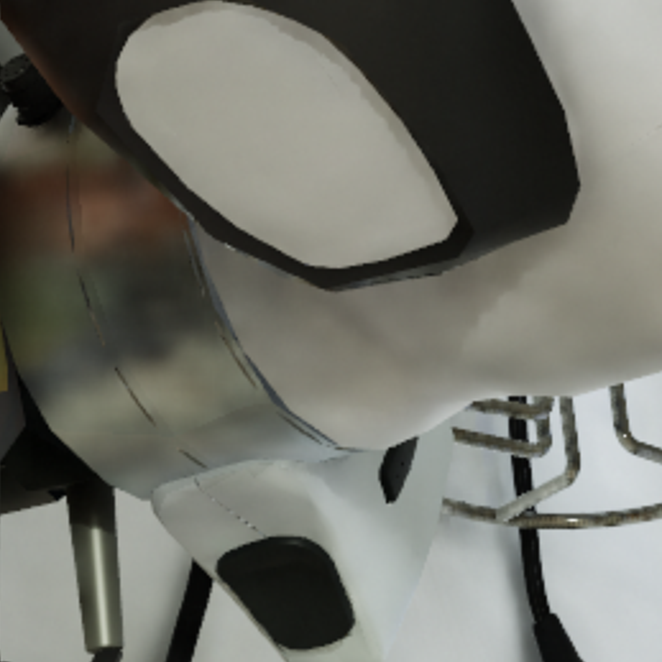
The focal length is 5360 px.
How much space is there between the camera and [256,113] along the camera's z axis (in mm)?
892

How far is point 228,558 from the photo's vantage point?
1021 mm

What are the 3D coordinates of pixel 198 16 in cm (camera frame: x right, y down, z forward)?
(-2.2, -5.1, 87.8)

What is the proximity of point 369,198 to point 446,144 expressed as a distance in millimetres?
22

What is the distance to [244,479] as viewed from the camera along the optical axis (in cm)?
99.7

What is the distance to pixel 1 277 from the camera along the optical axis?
988 millimetres

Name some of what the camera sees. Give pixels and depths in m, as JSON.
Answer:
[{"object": "wire paper towel holder", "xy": [571, 471], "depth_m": 1.610}]

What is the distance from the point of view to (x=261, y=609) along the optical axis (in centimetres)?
103.2

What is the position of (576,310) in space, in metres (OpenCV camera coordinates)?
(0.043, -0.004, 0.942)

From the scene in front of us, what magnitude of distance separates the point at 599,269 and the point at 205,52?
0.299 ft

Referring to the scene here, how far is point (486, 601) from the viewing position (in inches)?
64.61

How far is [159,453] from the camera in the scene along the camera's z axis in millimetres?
994

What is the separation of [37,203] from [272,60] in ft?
0.38

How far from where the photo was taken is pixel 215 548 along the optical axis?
1.02 metres
